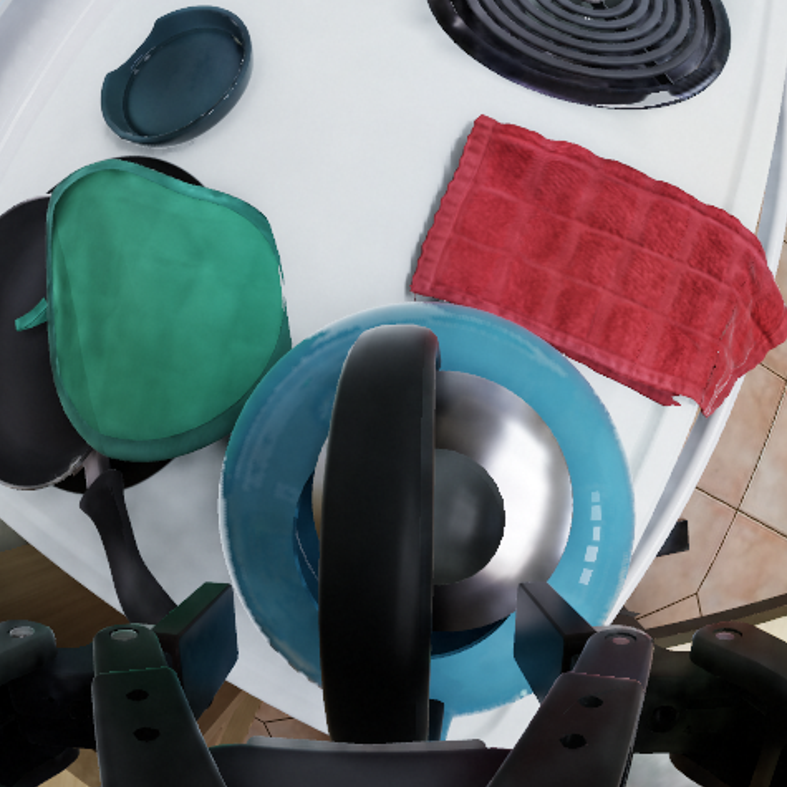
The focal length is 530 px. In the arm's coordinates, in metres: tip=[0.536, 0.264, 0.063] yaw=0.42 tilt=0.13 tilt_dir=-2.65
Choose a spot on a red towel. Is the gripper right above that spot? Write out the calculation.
Red towel: at (569, 222)
Where the gripper would land: (395, 569)
Offset right in the image ≈ 0.090 m
Offset up in the image ≈ 0.167 m
Image right, in the arm's axes = (cos(yaw), sin(yaw)) = (cos(0.42), sin(0.42)) = (0.913, 0.408)
Image up, in the arm's axes = (-sin(yaw), cos(yaw)) = (-0.408, 0.913)
Move = offset right × image right + offset up × image up = 0.090 × (0.913, 0.408) + 0.167 × (-0.408, 0.913) = (0.014, 0.189) m
Goal = tip + move = (0.536, 0.264) + (0.014, 0.189) = (0.550, 0.453) m
Distance to move = √(0.014² + 0.189²) = 0.190 m
Lined up (within 0.02 m)? 0.190 ≥ 0.02, so no
